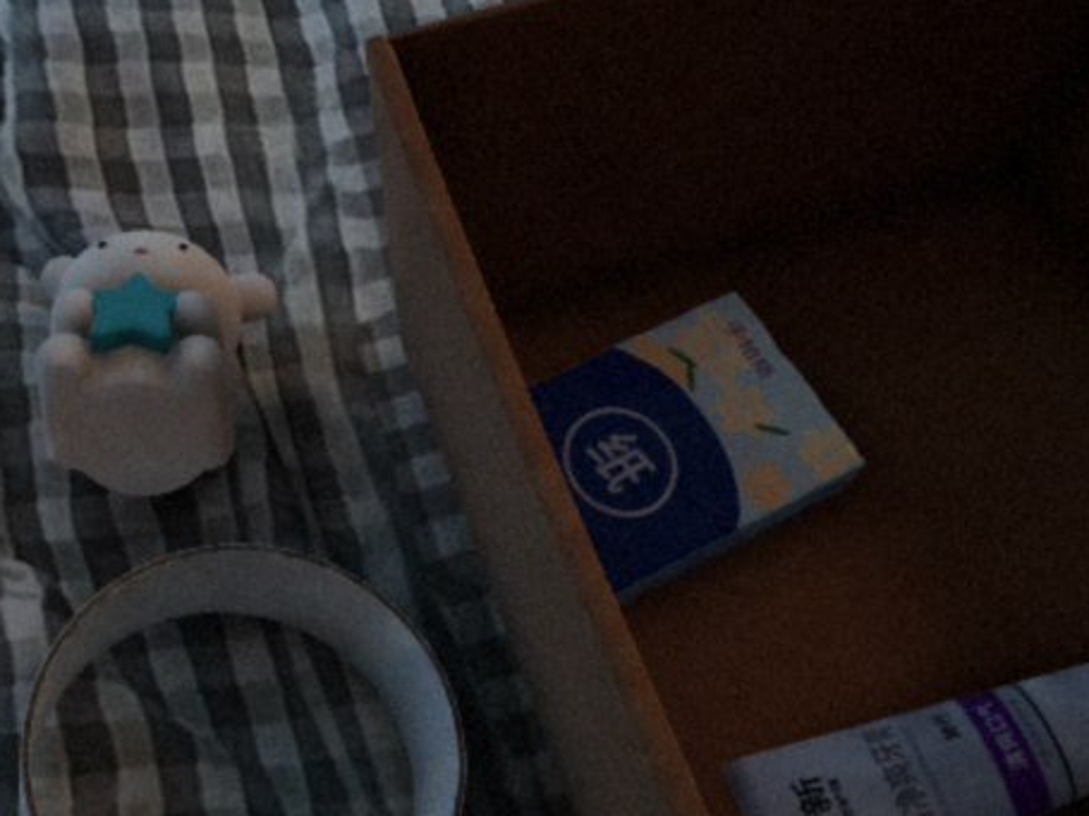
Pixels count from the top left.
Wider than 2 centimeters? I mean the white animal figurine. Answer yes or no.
yes
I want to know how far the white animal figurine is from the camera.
roughly 24.3 centimeters
